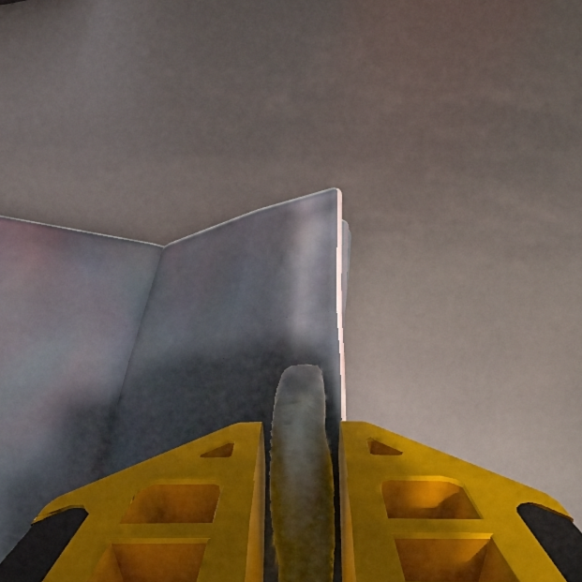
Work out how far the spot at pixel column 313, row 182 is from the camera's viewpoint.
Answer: Roughly 0.199 meters
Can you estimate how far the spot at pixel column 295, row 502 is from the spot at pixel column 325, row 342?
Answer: Roughly 0.036 meters
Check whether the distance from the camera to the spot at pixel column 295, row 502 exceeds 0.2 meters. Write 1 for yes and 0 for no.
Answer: 0
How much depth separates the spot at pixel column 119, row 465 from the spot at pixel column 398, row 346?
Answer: Roughly 0.036 meters
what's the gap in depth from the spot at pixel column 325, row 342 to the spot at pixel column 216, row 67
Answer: Roughly 0.108 meters
